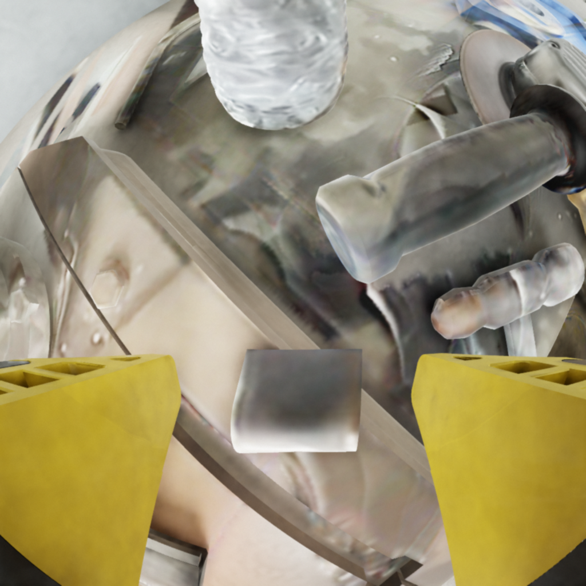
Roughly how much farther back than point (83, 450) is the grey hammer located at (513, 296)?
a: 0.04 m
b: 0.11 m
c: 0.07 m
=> c
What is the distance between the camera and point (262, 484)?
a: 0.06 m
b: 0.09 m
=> b
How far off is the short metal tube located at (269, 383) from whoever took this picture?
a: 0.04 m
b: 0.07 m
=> b
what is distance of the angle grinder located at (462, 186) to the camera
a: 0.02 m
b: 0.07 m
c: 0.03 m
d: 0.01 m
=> b
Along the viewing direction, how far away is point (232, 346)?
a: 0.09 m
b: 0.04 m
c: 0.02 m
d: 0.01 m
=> a
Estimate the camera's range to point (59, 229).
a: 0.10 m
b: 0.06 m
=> a
